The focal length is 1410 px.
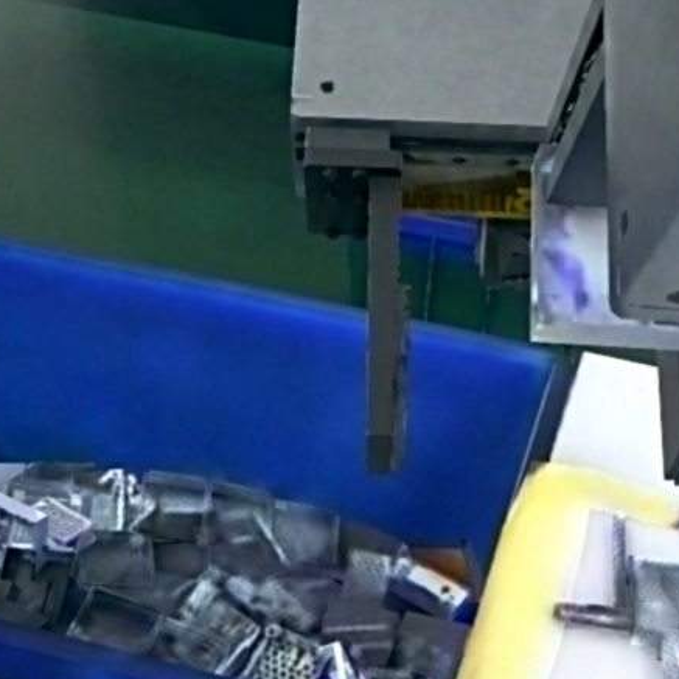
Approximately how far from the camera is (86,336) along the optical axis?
39.32 inches

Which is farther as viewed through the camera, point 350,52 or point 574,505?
point 574,505

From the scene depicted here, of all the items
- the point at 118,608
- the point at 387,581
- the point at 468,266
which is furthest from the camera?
the point at 468,266

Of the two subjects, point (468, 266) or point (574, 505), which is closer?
point (574, 505)

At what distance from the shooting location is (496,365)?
3.011 feet

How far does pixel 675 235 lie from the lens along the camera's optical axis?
0.17 meters

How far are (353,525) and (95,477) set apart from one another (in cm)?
17.4

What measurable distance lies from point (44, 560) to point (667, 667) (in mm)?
418

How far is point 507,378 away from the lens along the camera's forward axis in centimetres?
92.0

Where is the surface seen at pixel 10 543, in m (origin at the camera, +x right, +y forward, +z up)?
(-0.195, 0.845, -0.121)

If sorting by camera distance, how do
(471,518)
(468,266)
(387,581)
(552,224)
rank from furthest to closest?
(468,266) → (471,518) → (387,581) → (552,224)

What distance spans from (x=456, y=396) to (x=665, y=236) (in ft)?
2.51

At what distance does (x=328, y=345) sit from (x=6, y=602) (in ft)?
0.90

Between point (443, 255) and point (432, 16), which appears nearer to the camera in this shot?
point (432, 16)

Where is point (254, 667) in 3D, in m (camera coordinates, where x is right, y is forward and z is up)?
(-0.049, 0.809, -0.188)

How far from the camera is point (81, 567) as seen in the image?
0.85 meters

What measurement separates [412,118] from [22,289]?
64.8cm

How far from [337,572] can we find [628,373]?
26.2 cm

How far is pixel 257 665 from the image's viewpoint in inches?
31.89

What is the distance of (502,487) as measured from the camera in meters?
0.96

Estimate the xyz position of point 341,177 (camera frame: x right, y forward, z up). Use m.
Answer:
(0.000, 0.398, 0.046)

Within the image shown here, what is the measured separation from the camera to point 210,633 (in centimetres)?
81.0

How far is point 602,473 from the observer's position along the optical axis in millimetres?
669
